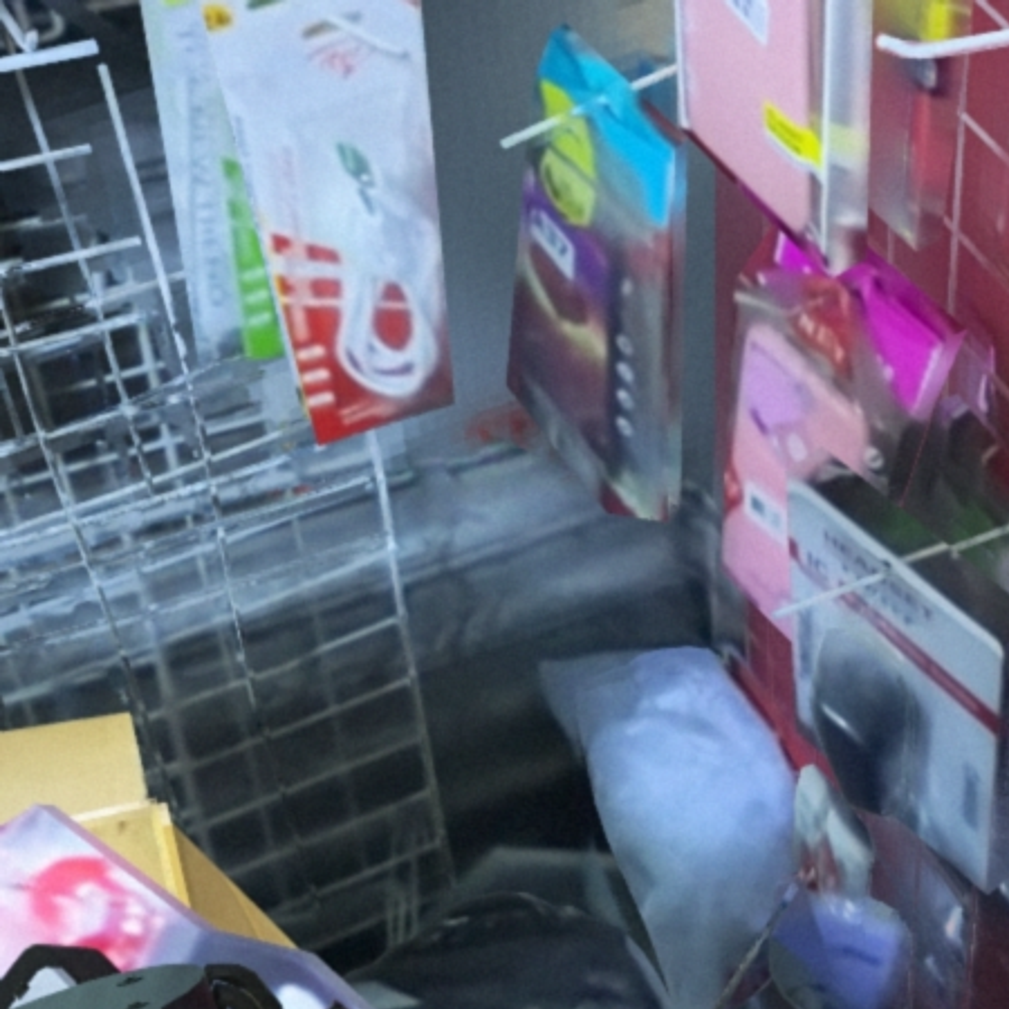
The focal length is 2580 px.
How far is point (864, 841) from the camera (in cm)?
116.6
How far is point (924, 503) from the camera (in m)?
1.097
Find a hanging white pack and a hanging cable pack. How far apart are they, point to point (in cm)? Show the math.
Hanging white pack: at (954, 669), depth ≈ 101.5 cm
Hanging cable pack: at (328, 160), depth ≈ 97.1 cm
Gap across the image ≈ 30.6 cm
Depth gap = 101.5 − 97.1 = 4.4 cm
Straight-line distance = √(gap across the image² + depth gap²) = √(30.6² + 4.4²) = 30.9 cm
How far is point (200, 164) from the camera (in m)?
1.035
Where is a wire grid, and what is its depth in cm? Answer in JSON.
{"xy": [124, 409], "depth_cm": 109.5}
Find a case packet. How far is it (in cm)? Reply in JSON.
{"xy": [575, 250], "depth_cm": 108.4}
